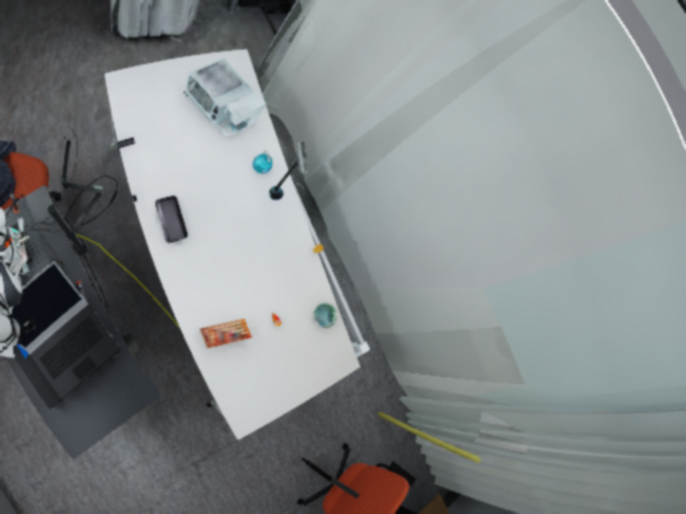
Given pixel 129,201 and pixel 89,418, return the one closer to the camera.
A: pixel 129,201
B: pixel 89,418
B
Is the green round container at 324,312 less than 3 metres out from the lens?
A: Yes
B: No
A
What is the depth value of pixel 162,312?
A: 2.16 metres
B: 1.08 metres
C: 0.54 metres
A
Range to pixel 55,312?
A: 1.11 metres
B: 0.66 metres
A
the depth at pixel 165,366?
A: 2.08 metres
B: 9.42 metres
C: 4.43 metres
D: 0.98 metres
A
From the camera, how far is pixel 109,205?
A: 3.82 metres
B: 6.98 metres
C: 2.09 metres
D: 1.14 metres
C
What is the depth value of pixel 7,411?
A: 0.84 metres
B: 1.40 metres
B
